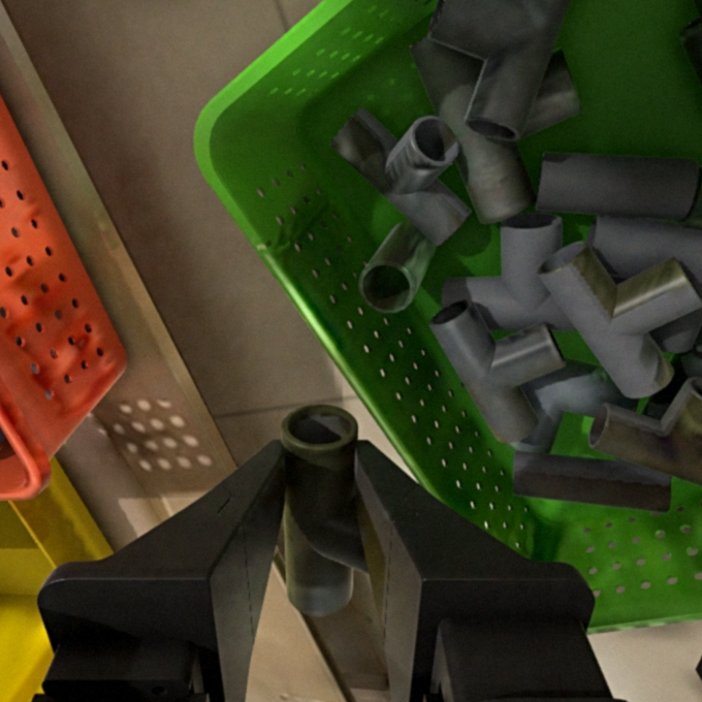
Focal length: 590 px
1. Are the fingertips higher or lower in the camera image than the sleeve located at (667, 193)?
lower
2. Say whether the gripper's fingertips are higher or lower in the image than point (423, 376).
lower
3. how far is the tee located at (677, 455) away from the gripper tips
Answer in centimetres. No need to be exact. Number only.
16
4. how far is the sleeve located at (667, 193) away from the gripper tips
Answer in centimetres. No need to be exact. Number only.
16
